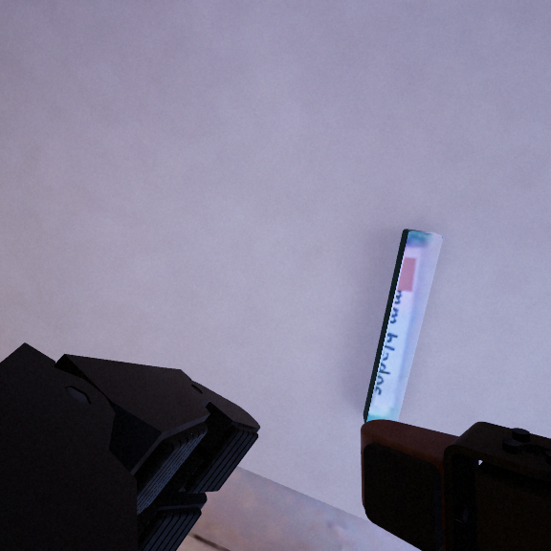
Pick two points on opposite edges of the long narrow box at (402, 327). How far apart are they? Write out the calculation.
Real span: about 1.9 cm
Opposite edges: (382, 323), (419, 331)
Span in pixels = sqrt((419 - 382)^2 + (331 - 323)^2) = 38 px
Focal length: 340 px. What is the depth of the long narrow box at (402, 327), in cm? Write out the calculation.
Depth = focal length * real span / span in pixels = 340 * 1.9 / 38 = 17.0 cm
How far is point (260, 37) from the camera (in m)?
0.169
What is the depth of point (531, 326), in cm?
18.9
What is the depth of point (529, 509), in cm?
7.2
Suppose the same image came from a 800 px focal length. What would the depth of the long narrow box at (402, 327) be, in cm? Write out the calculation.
Depth = focal length * real span / span in pixels = 800 * 1.9 / 38 = 40.0 cm
